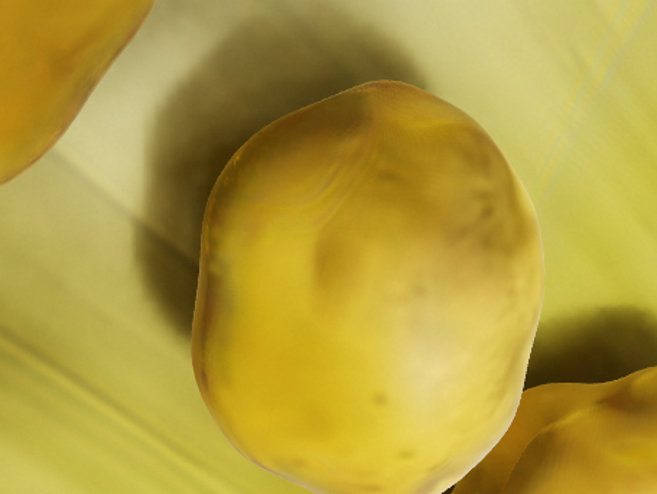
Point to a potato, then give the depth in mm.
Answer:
(376,312), 170 mm

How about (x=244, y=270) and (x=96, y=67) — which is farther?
(x=244, y=270)

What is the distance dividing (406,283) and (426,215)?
1.2 centimetres

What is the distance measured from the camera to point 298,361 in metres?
0.18

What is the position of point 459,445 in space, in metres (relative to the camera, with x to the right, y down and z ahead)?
(0.024, 0.036, 0.188)

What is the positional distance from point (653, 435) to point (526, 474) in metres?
0.03

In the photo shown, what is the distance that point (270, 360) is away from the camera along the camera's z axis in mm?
183

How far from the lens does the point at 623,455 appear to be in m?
0.24

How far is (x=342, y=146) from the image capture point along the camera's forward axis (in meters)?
0.18

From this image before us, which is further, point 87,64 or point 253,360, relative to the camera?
point 253,360

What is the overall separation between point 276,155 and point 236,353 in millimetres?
37

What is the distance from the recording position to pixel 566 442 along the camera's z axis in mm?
242

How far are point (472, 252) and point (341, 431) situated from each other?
0.04 meters

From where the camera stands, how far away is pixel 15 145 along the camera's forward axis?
0.494 feet

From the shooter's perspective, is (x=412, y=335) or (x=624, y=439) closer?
(x=412, y=335)

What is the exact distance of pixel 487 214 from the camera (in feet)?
0.57

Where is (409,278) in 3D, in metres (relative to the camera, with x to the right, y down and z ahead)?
(0.013, 0.005, 0.169)

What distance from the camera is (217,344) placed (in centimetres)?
18.8
